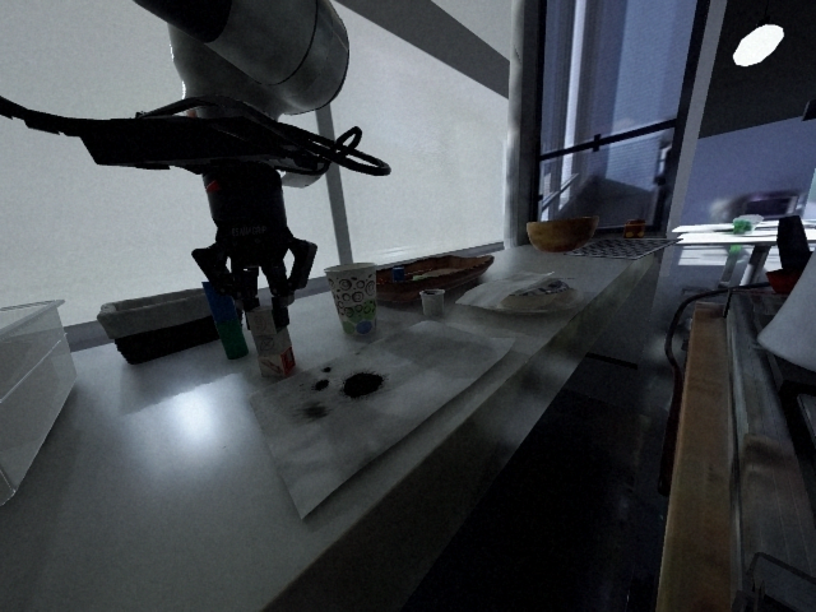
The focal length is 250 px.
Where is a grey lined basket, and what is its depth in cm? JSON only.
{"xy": [151, 330], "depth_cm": 39.0}
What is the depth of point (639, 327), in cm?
141.2
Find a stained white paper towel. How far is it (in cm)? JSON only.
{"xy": [425, 370], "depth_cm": 29.4}
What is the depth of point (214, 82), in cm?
23.1
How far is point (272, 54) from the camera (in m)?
0.199
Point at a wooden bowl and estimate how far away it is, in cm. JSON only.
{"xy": [580, 235], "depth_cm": 108.9}
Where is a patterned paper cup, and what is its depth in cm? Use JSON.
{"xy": [357, 278], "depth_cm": 38.0}
